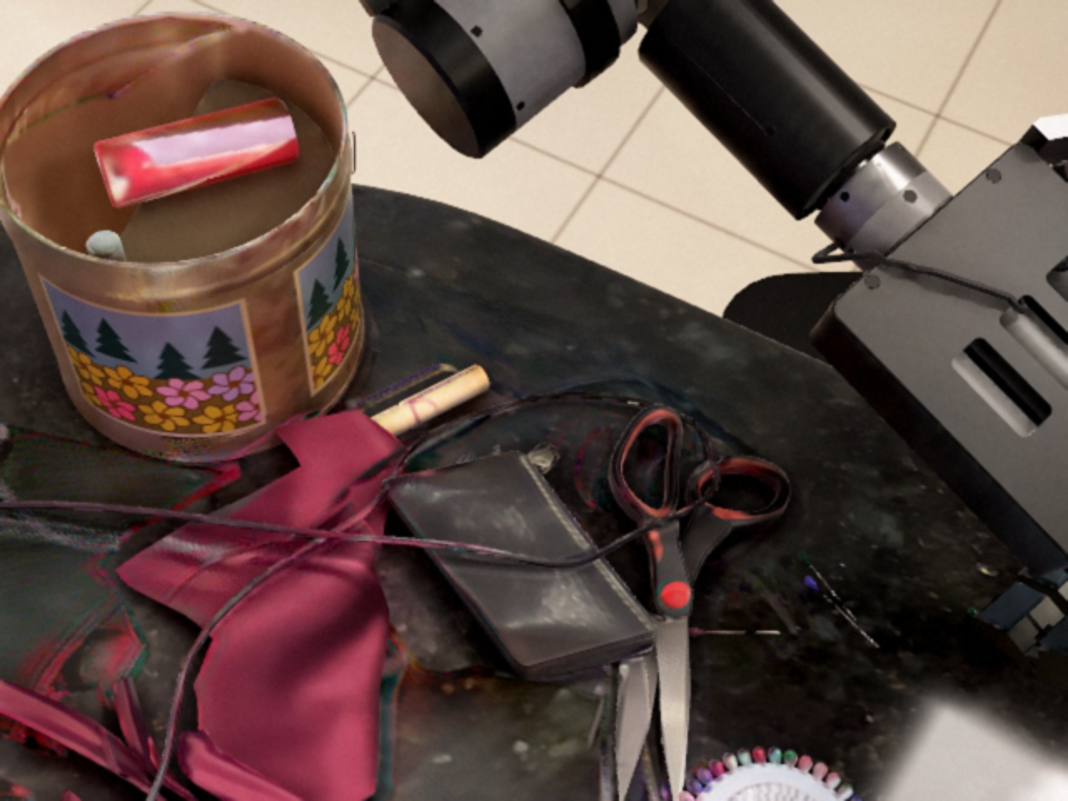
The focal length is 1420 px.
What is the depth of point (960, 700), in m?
0.599
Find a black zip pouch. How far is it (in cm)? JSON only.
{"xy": [533, 604], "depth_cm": 58.9}
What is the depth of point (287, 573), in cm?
60.0
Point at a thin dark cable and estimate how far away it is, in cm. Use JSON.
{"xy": [259, 579], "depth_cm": 58.7}
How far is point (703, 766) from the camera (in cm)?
57.7
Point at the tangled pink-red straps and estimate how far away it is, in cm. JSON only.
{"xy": [137, 763], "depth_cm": 55.2}
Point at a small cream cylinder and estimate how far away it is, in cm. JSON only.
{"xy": [409, 411], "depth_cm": 65.3}
